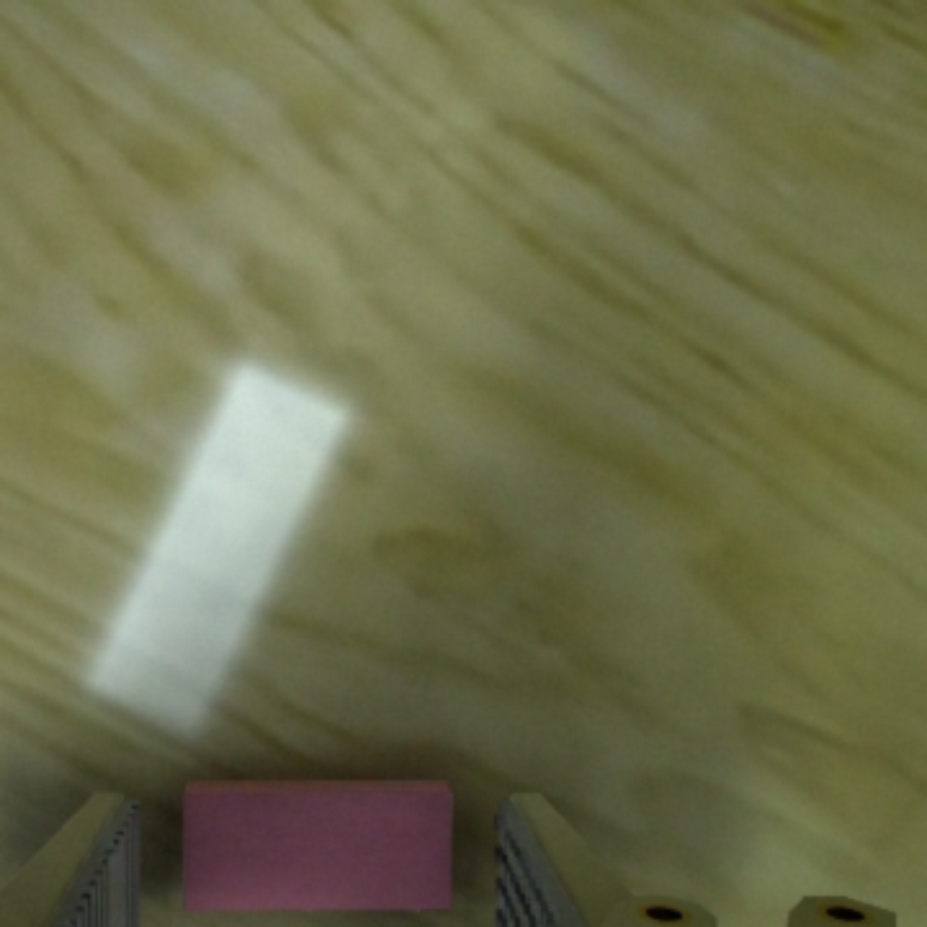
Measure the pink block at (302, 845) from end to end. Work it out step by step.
True size: about 4.5 cm
Edge pixels: (182, 845), (449, 845)
Size in the image = 449 - 182 = 267 px
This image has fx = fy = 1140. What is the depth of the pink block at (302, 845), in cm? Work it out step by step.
Depth = focal length * true size / size in the image = 1140 * 4.5 / 267 = 19.2 cm
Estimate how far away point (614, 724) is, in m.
0.200
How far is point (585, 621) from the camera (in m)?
0.200
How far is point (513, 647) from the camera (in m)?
0.200
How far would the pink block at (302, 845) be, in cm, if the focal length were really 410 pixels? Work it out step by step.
Depth = focal length * true size / size in the image = 410 * 4.5 / 267 = 6.9 cm
